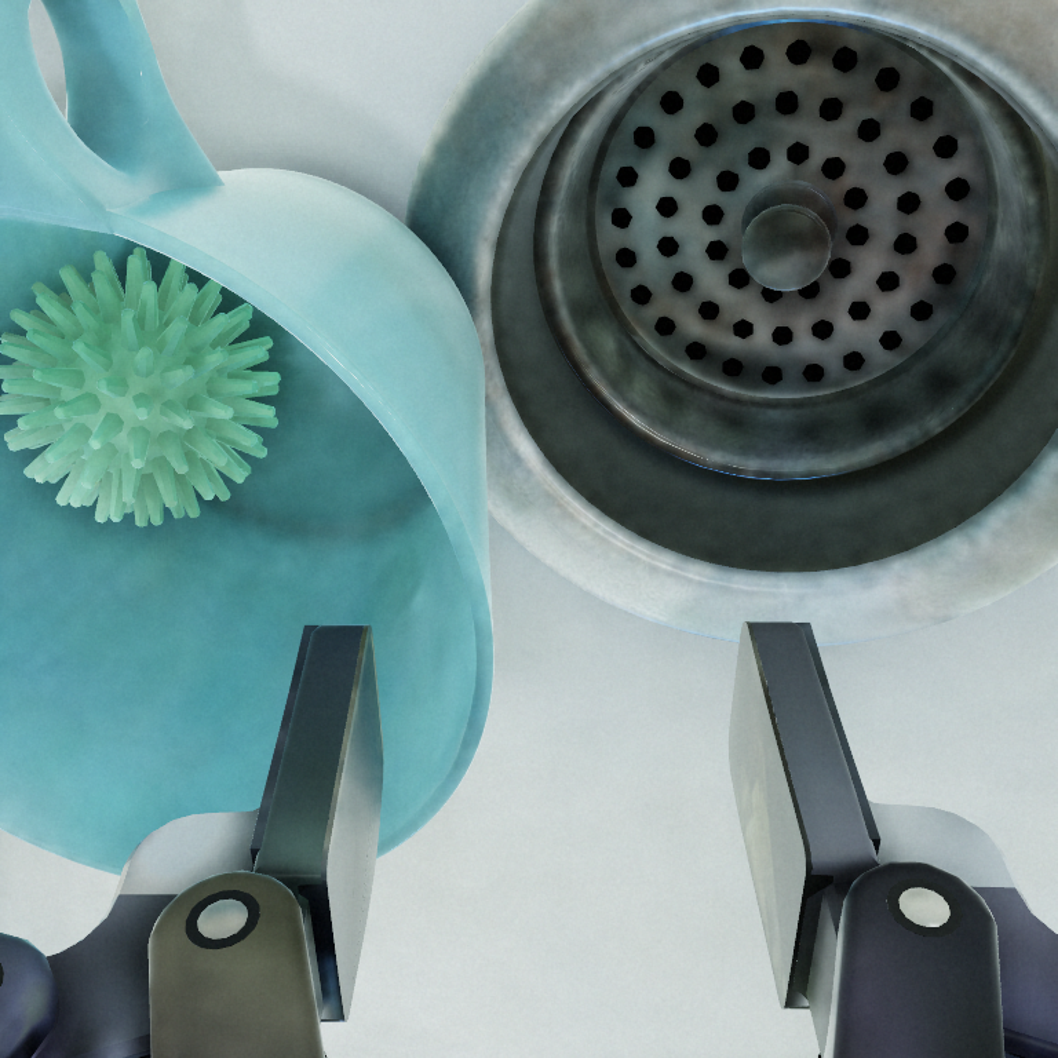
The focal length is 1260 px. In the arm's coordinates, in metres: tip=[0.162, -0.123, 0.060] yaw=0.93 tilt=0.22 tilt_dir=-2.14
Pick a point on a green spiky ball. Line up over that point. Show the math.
Green spiky ball: at (154, 415)
Where the gripper would land: (675, 315)
Error right in the image ≈ -0.063 m
Error up in the image ≈ 0.013 m (measured in the arm's xy plane; from this camera angle, the point appears below the landing spot)
Image right, in the arm's axes = (cos(yaw), sin(yaw)) = (cos(0.93), sin(0.93)) = (0.598, 0.802)
Image up, in the arm's axes = (-sin(yaw), cos(yaw)) = (-0.802, 0.598)
Move = error right * image right + error up * image up = -0.063 * (0.598, 0.802) + 0.013 * (-0.802, 0.598) = (-0.048, -0.043) m
New position = tip + move = (0.162, -0.123) + (-0.048, -0.043) = (0.114, -0.166) m
Length of the move = sqrt((-0.048)^2 + (-0.043)^2) = 0.064 m
Lined up before moving (within 0.02 m)? 0.064 >= 0.02, so no
